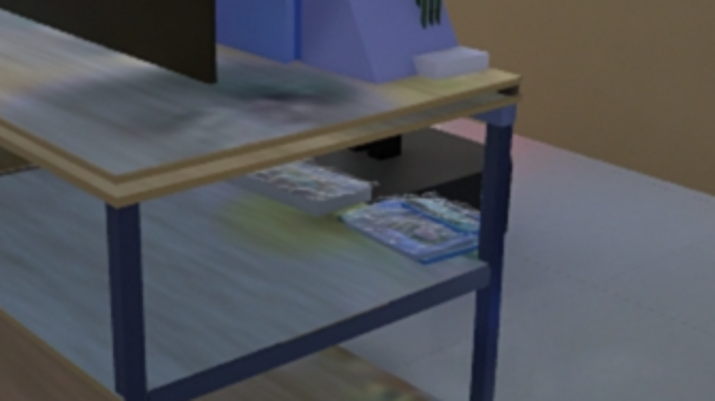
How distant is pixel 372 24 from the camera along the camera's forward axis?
79.56 inches

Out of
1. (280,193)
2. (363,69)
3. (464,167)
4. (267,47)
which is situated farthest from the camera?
(464,167)

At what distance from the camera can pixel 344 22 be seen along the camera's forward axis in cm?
202.2

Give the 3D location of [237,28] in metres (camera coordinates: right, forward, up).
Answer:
(-0.223, 2.204, 0.321)

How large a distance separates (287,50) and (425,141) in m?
1.34

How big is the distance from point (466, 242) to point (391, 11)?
1.484 feet

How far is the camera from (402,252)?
215.4cm

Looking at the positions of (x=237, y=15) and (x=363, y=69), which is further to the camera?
(x=237, y=15)

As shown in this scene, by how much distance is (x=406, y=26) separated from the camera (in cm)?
206.7

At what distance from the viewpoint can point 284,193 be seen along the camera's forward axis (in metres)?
2.42

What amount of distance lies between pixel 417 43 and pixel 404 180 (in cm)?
104.9

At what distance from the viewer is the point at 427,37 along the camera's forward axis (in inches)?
82.36

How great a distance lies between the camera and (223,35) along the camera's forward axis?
2243mm

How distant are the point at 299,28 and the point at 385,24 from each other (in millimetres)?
176

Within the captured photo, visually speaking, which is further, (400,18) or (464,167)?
(464,167)

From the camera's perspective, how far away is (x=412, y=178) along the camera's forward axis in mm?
3116

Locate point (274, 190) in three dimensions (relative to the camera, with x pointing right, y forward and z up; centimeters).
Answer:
(-17.2, 244.1, 2.0)
